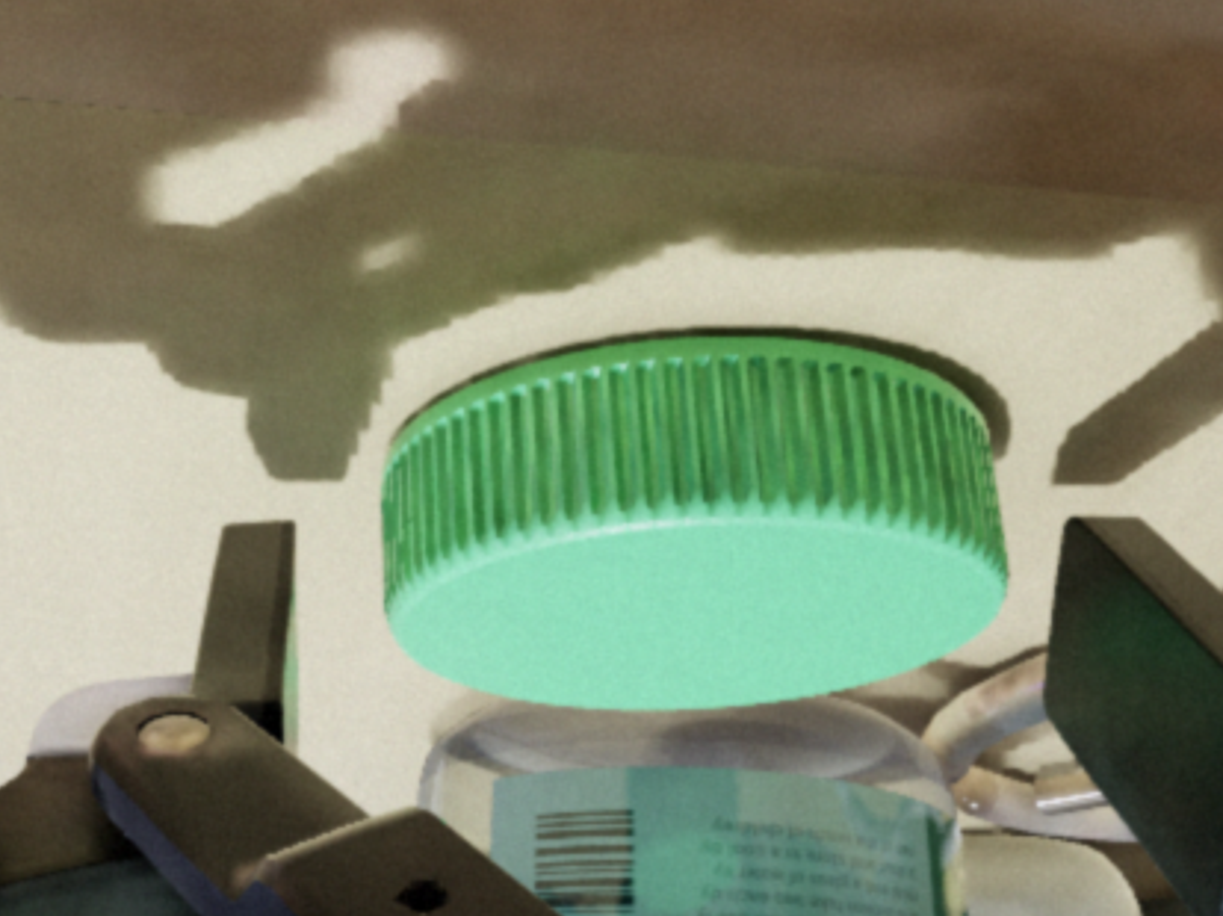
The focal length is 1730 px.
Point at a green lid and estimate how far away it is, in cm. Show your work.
Location: (580, 480)
Endpoints: (381, 523), (1001, 523)
Size in pixels = 1001 − 381 = 620 px
Actual size ≈ 5.6 cm
Distance from the camera = focal length × actual size / size in pixels = 1730 × 5.6 / 620 = 15.6 cm
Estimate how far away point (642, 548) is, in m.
0.147
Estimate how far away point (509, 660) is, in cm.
17.6
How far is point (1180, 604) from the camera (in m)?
0.145
